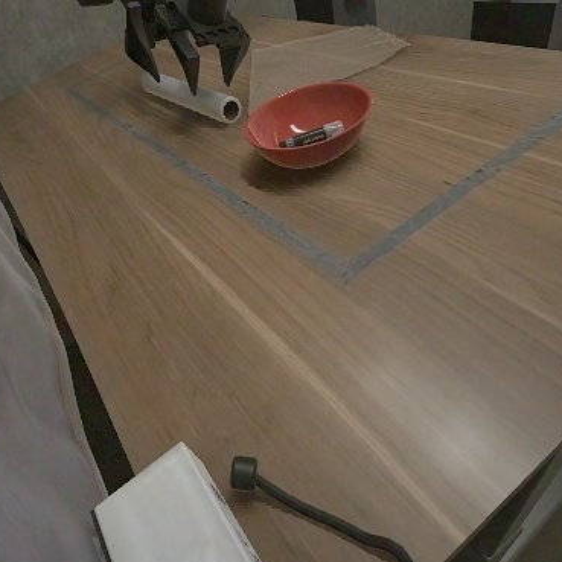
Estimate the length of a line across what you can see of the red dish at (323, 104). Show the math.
Real span ≈ 15.4 cm
Edge pixels: (258, 151), (371, 94)
Span in the image = sqrt((371 - 258)^2 + (151 - 94)^2) = 127 px
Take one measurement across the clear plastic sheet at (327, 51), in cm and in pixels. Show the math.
Real span ≈ 25.6 cm
Edge pixels: (249, 82), (383, 30)
Span in the image = sqrt((383 - 249)^2 + (82 - 30)^2) = 144 px
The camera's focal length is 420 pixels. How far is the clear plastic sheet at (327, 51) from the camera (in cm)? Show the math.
Distance = focal length * real span / span in the image = 420 * 25.6 / 144 = 74.7 cm
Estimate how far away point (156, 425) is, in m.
0.358
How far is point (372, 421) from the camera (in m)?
0.309
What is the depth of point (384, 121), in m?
0.573
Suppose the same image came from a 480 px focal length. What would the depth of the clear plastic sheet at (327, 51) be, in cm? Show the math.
Distance = focal length * real span / span in the image = 480 * 25.6 / 144 = 85.3 cm
